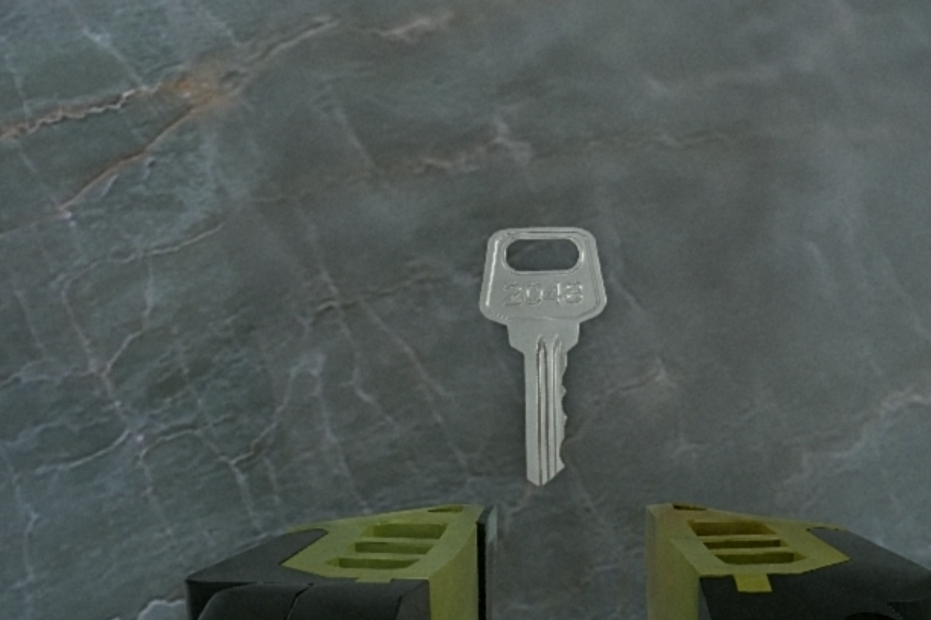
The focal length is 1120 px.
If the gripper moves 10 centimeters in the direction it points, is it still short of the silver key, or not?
No.

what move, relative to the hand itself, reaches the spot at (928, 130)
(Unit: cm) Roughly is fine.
right by 7, up by 6, forward by 7

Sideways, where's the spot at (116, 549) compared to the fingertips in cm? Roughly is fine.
left by 9

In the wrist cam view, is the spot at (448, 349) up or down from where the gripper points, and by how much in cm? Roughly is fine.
up by 2

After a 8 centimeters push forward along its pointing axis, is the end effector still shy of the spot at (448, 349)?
No.

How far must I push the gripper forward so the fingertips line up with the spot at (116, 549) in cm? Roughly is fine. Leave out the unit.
3

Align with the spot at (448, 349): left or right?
left

